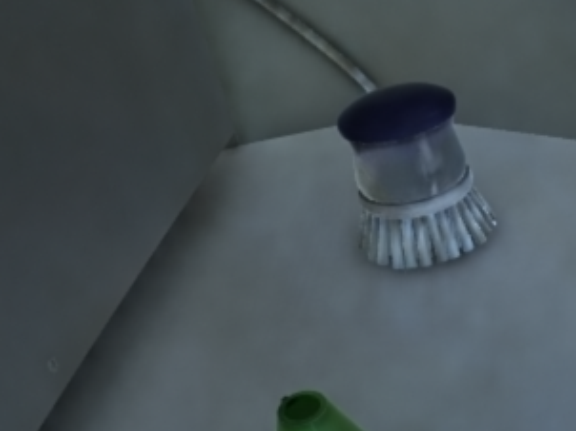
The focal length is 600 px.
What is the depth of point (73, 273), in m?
0.241
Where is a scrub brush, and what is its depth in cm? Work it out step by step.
Pixel: (412, 208)
Endpoints: (362, 210), (472, 183)
Apparent size = sqrt((472 - 362)**2 + (210 - 183)**2) = 113 px
Real size ~ 5.4 cm
Distance = focal length * real size / apparent size = 600 * 5.4 / 113 = 28.7 cm
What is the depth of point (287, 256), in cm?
32.2
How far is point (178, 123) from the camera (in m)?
0.376
